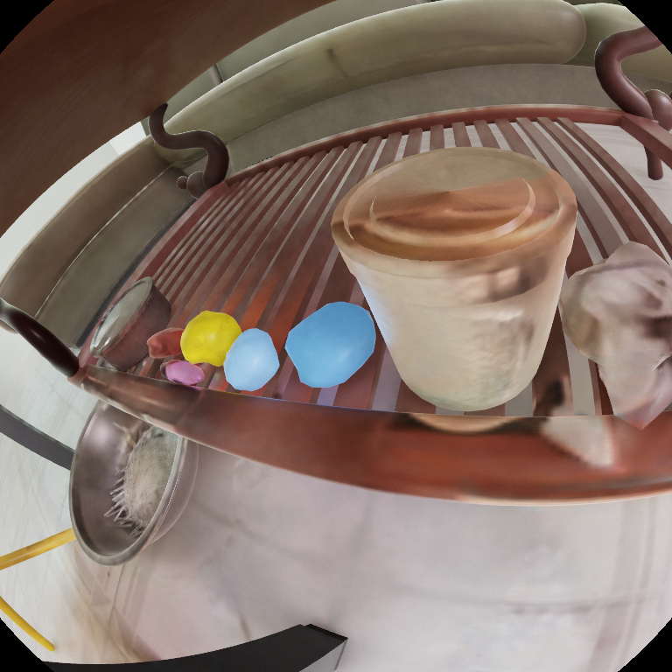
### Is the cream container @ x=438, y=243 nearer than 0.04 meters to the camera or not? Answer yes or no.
no

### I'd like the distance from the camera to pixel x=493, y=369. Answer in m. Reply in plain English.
Pixel x=493, y=369 is at a depth of 0.110 meters.

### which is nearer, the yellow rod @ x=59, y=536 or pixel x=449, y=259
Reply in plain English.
Of the yellow rod @ x=59, y=536 and pixel x=449, y=259, the lower depth value goes to pixel x=449, y=259.

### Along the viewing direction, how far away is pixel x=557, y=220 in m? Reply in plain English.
From where the picture was taken, pixel x=557, y=220 is about 0.070 meters away.

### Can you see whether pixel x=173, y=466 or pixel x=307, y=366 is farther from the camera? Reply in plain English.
Of pixel x=173, y=466 and pixel x=307, y=366, the more distant from the viewpoint is pixel x=173, y=466.

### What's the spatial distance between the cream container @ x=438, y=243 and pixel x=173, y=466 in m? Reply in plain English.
Going straight from the cream container @ x=438, y=243 to pixel x=173, y=466 covers 0.292 meters.

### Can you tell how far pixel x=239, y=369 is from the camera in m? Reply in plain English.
Judging by eye, pixel x=239, y=369 is 0.188 meters from the camera.

